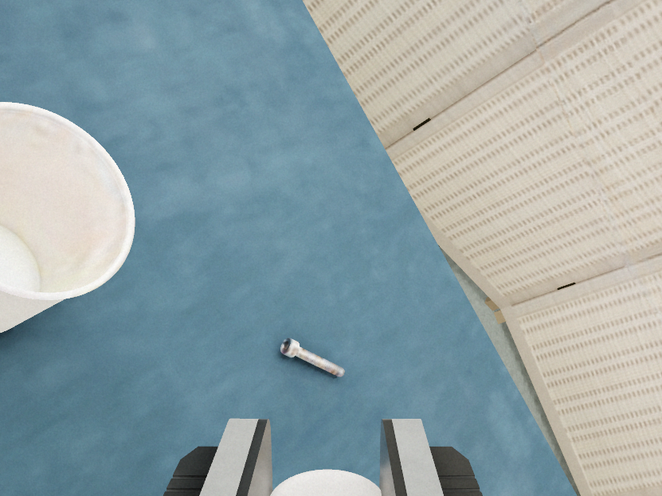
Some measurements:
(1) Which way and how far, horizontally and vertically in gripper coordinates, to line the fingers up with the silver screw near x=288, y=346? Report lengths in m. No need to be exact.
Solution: 0.03 m left, then 0.07 m down
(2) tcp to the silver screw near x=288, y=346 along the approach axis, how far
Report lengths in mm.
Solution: 285 mm
